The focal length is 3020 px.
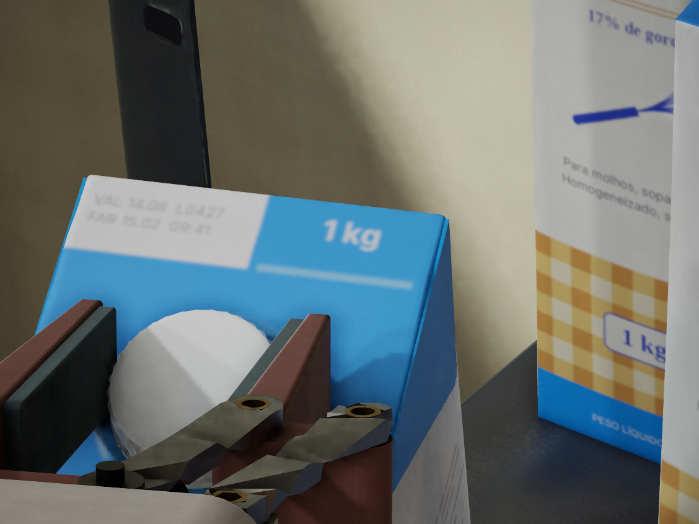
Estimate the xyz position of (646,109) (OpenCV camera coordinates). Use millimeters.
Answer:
(76, -39, 777)

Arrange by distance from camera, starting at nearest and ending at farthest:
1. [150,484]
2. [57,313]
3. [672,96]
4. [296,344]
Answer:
1. [150,484]
2. [296,344]
3. [57,313]
4. [672,96]

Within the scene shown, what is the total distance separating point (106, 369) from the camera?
22.31 inches

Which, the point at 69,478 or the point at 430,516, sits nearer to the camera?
the point at 69,478

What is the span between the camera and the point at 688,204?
69.1 centimetres

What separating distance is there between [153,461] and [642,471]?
1.275ft

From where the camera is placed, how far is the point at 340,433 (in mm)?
484

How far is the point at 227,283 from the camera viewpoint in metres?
0.59

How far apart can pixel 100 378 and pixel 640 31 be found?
0.25 metres

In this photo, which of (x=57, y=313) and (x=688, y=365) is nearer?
(x=57, y=313)

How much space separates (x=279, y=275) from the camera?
585 millimetres

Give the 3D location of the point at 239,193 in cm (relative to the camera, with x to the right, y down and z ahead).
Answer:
(-2.2, -1.4, 59.8)

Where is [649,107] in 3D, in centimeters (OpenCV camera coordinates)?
(7.7, -4.0, 77.6)

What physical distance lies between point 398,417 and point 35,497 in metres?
0.14

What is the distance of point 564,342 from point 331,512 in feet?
1.16

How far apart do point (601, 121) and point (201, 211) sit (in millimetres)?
216

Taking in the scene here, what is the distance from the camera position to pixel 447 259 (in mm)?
590

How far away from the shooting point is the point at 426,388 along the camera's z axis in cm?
58.3

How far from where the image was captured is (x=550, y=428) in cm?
85.9

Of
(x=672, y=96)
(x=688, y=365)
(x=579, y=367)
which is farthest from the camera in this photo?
(x=579, y=367)

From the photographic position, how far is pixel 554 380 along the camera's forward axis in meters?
0.85

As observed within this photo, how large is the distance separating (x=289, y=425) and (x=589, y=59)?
300 mm

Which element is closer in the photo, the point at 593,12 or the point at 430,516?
the point at 430,516
